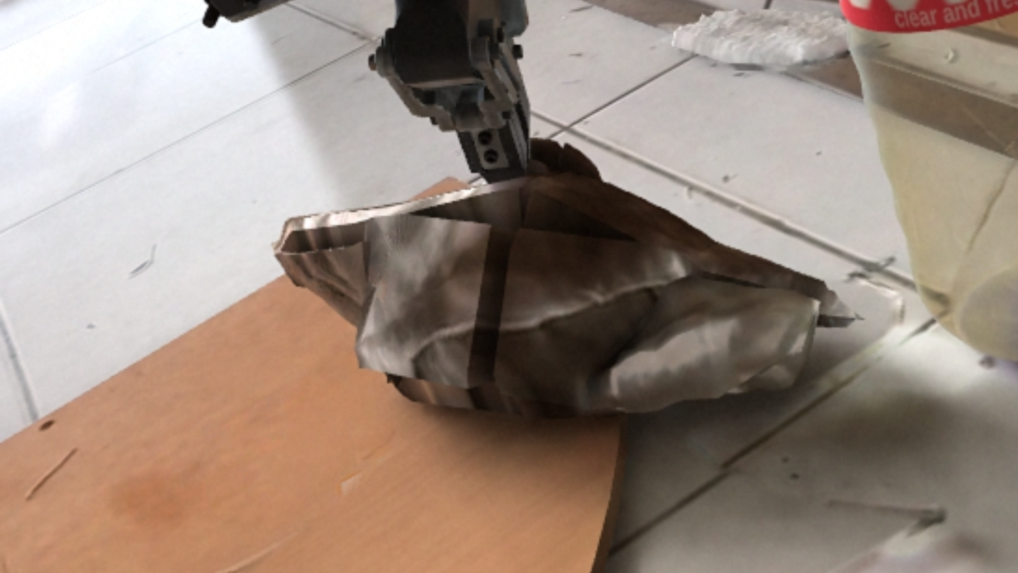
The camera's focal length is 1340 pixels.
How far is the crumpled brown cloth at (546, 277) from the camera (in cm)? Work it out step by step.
Physical span ~ 18.0 cm
Endpoints: (308, 289), (784, 267)
Span in pixels = sqrt((784 - 308)**2 + (289 - 267)**2) = 477 px
Depth = focal length * physical span / span in pixels = 1340 * 18.0 / 477 = 50.6 cm
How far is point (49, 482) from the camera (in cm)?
57.6
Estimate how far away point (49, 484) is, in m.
0.57
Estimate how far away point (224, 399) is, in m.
0.59
